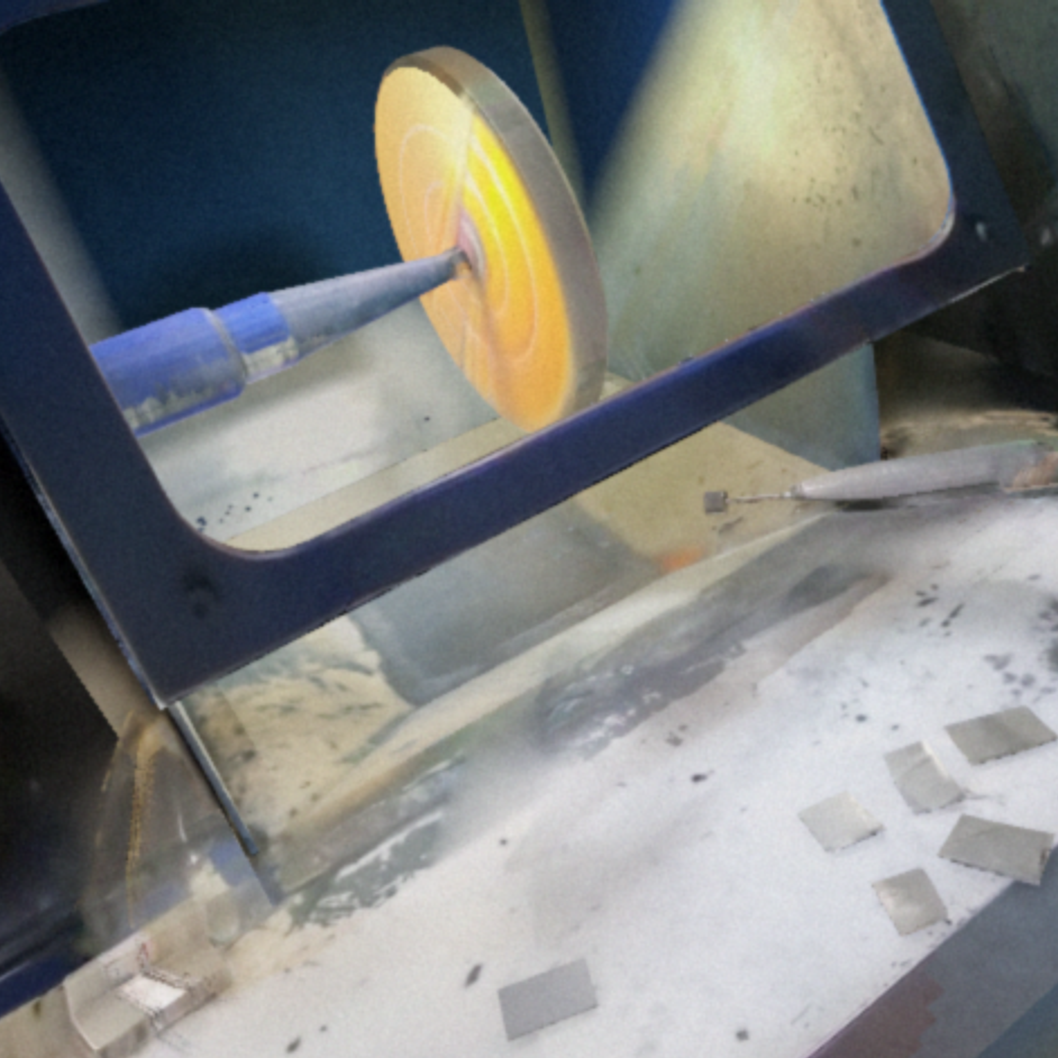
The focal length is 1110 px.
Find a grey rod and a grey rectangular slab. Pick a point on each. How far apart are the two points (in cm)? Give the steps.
Grey rod: pixel (1016, 472), depth ≈ 59.6 cm
Grey rectangular slab: pixel (555, 996), depth ≈ 39.3 cm
Gap across the image ≈ 29.9 cm
Depth gap = 59.6 - 39.3 = 20.3 cm
Distance = sqrt(gap across the image^2 + depth gap^2) = sqrt(29.9^2 + 20.3^2) = 36.1 cm
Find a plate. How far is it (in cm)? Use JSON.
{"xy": [838, 827], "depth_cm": 43.4}
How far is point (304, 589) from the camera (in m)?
0.339
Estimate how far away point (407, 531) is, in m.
0.354
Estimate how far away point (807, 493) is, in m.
0.623
